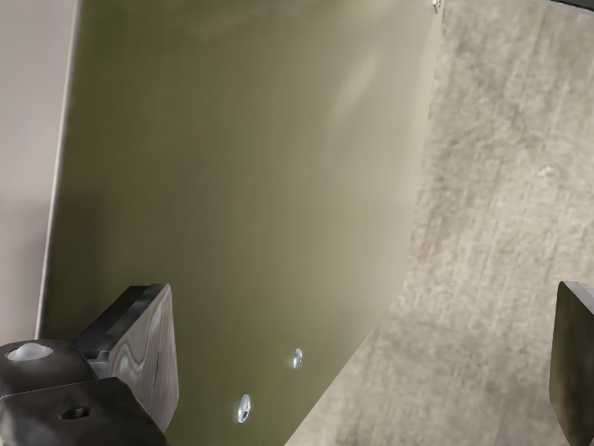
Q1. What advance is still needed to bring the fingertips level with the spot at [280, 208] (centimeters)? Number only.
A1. 12.4

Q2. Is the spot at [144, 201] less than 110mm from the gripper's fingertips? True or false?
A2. true

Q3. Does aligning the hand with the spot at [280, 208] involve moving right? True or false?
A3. false

